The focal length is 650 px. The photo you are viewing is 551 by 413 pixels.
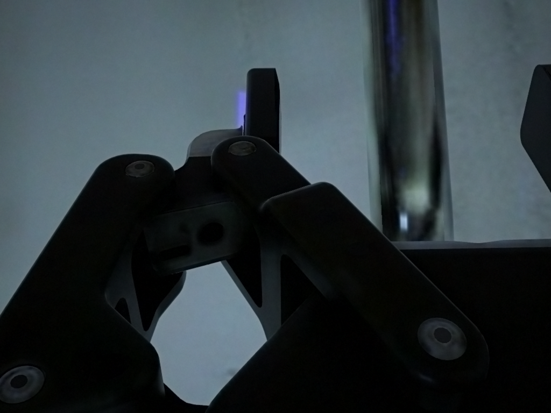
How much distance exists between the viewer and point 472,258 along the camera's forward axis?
0.098 meters

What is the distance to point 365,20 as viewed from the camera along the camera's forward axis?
173 millimetres

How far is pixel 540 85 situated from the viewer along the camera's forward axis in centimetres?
15.5

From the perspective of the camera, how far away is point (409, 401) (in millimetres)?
77

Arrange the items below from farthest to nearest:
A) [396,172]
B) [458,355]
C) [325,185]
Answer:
1. [396,172]
2. [325,185]
3. [458,355]

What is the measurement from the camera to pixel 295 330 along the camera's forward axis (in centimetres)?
8.6

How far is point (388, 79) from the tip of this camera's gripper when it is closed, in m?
0.005

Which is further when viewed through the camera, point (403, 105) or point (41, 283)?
point (403, 105)

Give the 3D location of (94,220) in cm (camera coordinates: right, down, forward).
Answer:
(-2.9, 0.2, 10.2)

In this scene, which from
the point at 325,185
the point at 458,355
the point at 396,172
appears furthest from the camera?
the point at 396,172

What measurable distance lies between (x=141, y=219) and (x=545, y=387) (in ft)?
0.212

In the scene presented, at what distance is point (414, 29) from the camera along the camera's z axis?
16.5 cm

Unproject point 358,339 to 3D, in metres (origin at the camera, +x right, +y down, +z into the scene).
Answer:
(0.011, 0.017, 0.085)

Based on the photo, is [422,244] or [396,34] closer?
[422,244]

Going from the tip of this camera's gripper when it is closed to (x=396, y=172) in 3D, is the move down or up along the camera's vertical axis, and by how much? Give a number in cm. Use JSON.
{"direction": "down", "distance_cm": 2.2}

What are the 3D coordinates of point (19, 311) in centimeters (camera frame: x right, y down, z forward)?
(-3.4, 1.4, 8.7)

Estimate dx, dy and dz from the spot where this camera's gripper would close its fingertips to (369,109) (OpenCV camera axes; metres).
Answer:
(-0.007, 0.005, 0.000)

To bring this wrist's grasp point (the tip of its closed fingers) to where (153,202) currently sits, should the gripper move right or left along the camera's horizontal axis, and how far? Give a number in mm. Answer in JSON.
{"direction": "left", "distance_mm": 52}

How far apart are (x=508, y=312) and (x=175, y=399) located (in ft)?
0.152

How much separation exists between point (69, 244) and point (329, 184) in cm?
4.1

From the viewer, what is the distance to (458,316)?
0.258ft

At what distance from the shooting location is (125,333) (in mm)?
83

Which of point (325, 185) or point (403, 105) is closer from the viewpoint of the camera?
point (325, 185)

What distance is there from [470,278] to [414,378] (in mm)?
26

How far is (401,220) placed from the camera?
0.518ft
